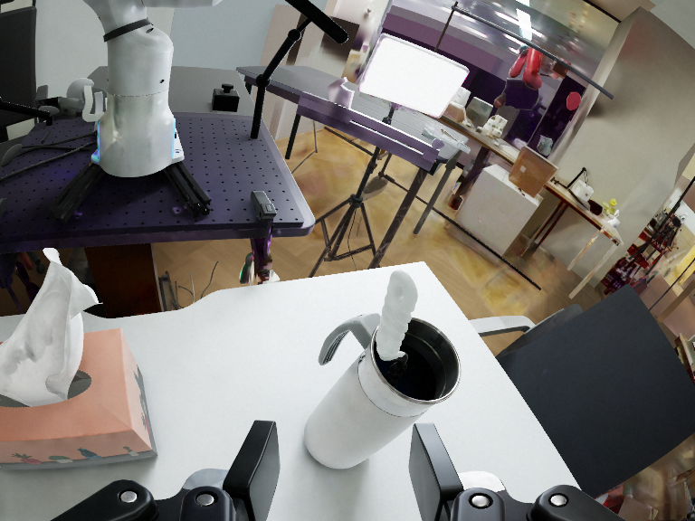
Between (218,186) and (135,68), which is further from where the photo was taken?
(218,186)

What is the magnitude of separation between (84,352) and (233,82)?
1231mm

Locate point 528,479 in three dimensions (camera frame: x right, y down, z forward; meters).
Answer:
(0.308, 0.375, 0.403)

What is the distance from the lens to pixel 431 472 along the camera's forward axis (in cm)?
7.1

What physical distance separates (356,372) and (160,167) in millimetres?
479

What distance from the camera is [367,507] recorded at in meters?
0.331

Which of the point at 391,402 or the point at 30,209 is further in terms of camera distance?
the point at 30,209

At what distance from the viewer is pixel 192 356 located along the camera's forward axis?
0.411m

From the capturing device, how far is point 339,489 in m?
0.341

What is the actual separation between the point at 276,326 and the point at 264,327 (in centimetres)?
1.9

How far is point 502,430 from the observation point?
0.471m

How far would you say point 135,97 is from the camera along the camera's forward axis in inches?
14.83

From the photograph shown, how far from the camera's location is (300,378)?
1.466 ft

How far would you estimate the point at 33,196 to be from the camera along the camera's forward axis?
1.241 feet

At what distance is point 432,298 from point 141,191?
61.1 centimetres

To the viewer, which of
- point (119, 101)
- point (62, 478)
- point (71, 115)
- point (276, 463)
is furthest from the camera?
point (71, 115)

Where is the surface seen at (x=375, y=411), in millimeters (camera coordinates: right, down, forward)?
(23, 125, 248)
